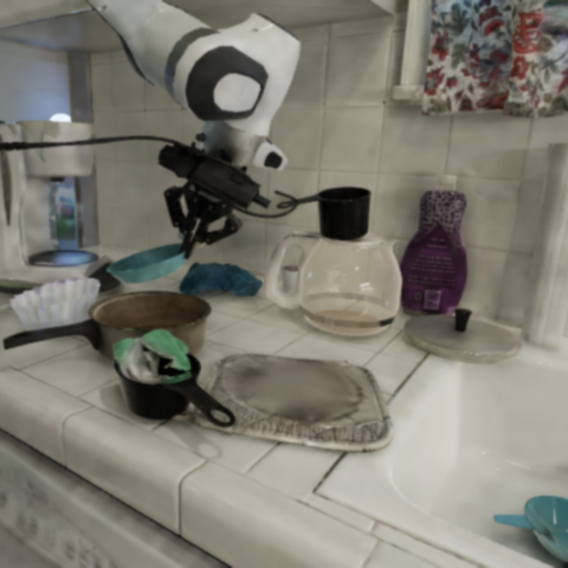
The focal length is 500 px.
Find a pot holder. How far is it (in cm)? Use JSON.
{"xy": [321, 398], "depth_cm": 54.9}
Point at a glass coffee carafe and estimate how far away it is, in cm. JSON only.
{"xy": [359, 271], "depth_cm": 71.0}
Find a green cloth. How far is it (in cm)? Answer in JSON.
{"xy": [126, 355], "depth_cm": 52.5}
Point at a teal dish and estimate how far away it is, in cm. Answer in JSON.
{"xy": [143, 269], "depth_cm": 76.8}
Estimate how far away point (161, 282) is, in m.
1.026
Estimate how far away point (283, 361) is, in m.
0.640
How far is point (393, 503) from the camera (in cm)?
40.1
